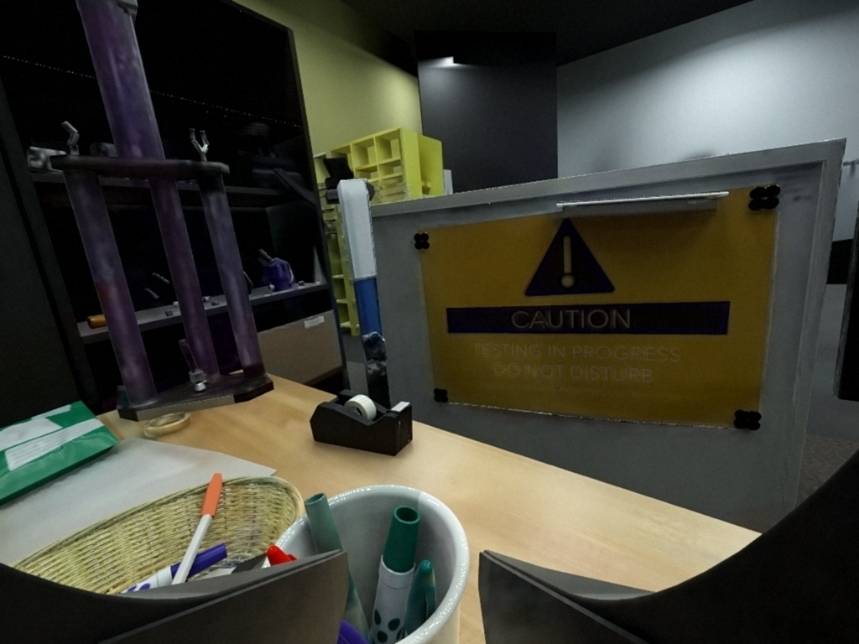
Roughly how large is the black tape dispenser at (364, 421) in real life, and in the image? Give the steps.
True size: about 14.0 cm
Endpoints: (313, 412), (412, 431)
Size in the image = sqrt((412 - 313)^2 + (431 - 412)^2) = 101 px
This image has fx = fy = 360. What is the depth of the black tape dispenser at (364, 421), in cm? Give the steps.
Depth = focal length * true size / size in the image = 360 * 14.0 / 101 = 49.9 cm
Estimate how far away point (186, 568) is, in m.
0.273
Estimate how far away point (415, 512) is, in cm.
19.0
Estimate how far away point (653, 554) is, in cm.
29.7
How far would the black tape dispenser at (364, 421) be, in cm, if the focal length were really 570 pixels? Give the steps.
Depth = focal length * true size / size in the image = 570 * 14.0 / 101 = 79.0 cm
